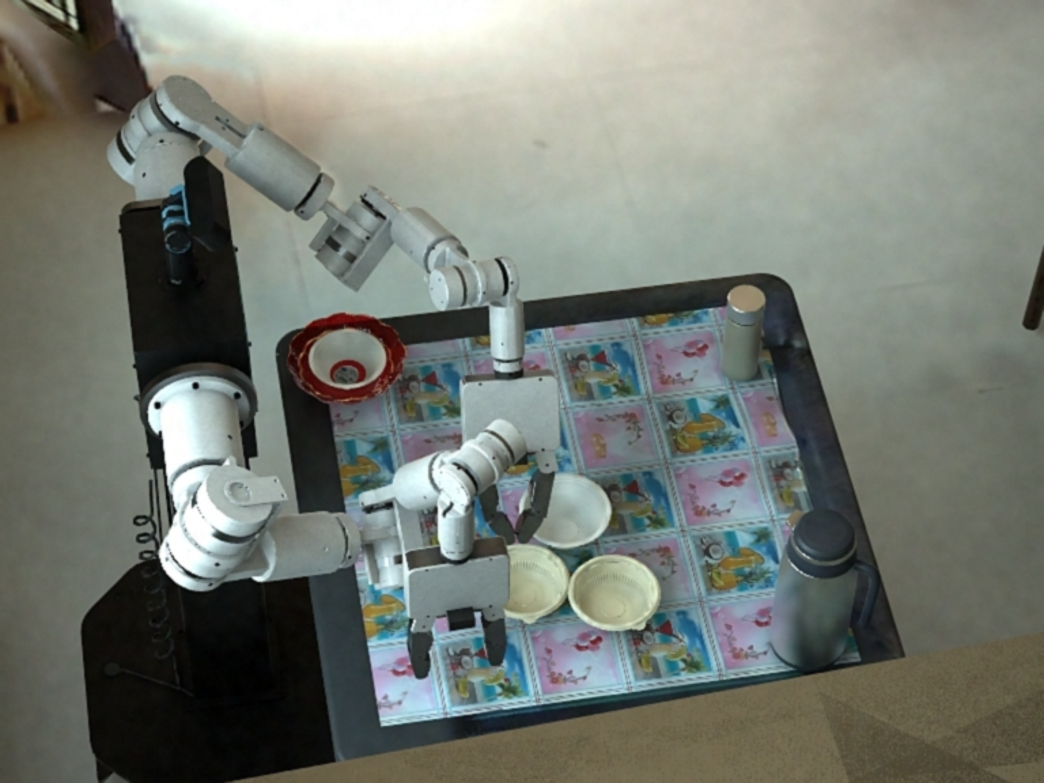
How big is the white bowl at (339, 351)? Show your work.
Physical size ≈ 13.3 cm
Edge pixels: (308, 358), (385, 358)
Size in pixels = 385 − 308 = 77 px
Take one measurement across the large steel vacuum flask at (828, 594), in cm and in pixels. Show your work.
Physical size ≈ 15.8 cm
Edge pixels: (776, 586), (876, 602)
Size in pixels = √((876 − 776)² + (602 − 586)²) = 101 px
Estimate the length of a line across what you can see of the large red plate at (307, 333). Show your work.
Physical size ≈ 19.8 cm
Edge pixels: (288, 355), (402, 363)
Size in pixels = √((402 − 288)² + (363 − 355)²) = 114 px
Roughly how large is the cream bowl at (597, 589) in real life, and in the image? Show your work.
Physical size ≈ 14.9 cm
Edge pixels: (568, 592), (660, 592)
Size in pixels = 660 − 568 = 92 px
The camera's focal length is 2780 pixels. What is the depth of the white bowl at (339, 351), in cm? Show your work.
Distance = focal length × physical size / size in pixels = 2780 × 13.3 / 77 = 480.2 cm
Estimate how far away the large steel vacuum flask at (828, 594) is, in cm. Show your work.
Distance = focal length × physical size / size in pixels = 2780 × 15.8 / 101 = 434.9 cm
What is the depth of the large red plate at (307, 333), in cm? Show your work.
Distance = focal length × physical size / size in pixels = 2780 × 19.8 / 114 = 482.8 cm
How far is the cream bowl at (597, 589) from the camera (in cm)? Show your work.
Distance = focal length × physical size / size in pixels = 2780 × 14.9 / 92 = 450.2 cm
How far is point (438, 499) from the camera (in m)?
3.996
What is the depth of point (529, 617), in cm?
447.0
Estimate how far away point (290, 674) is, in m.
4.965
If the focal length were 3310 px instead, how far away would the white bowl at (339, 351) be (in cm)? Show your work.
Distance = focal length × physical size / size in pixels = 3310 × 13.3 / 77 = 571.7 cm
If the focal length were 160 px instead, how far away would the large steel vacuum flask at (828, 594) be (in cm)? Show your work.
Distance = focal length × physical size / size in pixels = 160 × 15.8 / 101 = 25.0 cm
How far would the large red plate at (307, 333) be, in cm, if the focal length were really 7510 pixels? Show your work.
Distance = focal length × physical size / size in pixels = 7510 × 19.8 / 114 = 1304.4 cm
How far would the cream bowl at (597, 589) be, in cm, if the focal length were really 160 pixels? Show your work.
Distance = focal length × physical size / size in pixels = 160 × 14.9 / 92 = 25.9 cm
